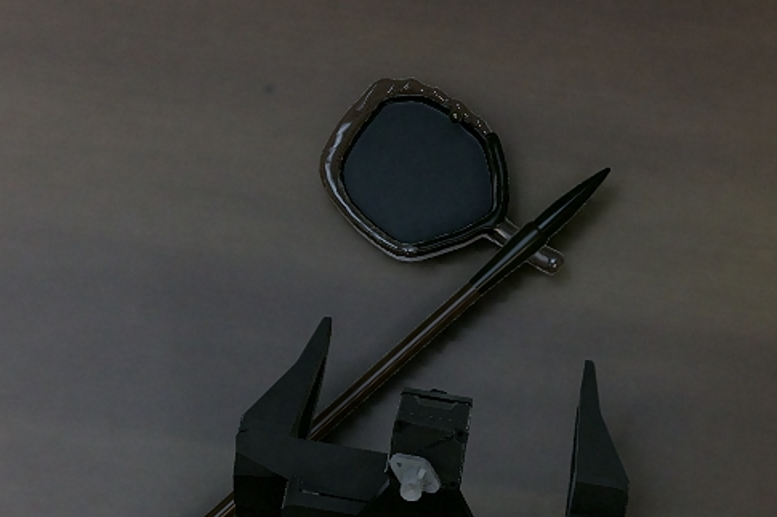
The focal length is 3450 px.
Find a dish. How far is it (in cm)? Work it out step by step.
Pixel: (390, 191)
Endpoints: (322, 184), (503, 150)
Apparent size = √((503 - 322)² + (184 - 150)²) = 184 px
Physical size ≈ 7.4 cm
Depth = focal length · physical size / apparent size = 3450 · 7.4 / 184 = 138.8 cm
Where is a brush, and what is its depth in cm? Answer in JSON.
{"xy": [353, 397], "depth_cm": 137.3}
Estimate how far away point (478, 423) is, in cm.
138.9
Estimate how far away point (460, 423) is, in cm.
118.7
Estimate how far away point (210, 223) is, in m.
1.407
